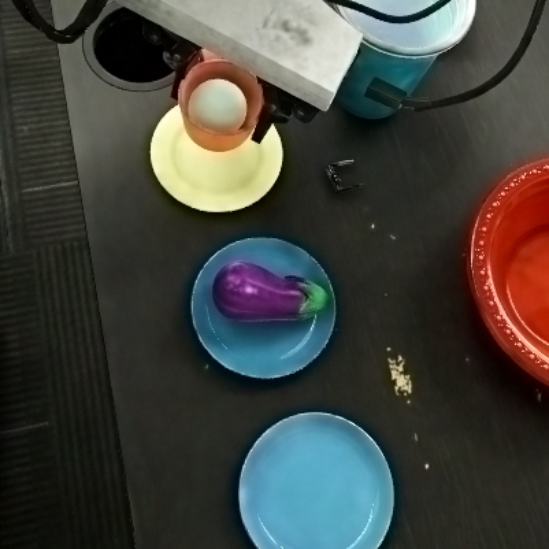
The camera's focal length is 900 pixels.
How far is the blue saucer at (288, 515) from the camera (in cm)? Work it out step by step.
Actual size ≈ 9.8 cm
Opposite edges: (238, 496), (394, 496)
Size in the image = 394 − 238 = 156 px
Depth = focal length × actual size / size in the image = 900 × 9.8 / 156 = 56.5 cm
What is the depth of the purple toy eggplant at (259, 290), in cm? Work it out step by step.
Actual size ≈ 7.6 cm
Opposite edges: (212, 290), (324, 290)
Size in the image = 324 − 212 = 112 px
Depth = focal length × actual size / size in the image = 900 × 7.6 / 112 = 61.1 cm
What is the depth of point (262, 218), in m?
0.65
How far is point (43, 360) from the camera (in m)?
1.32
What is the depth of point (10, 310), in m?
1.34
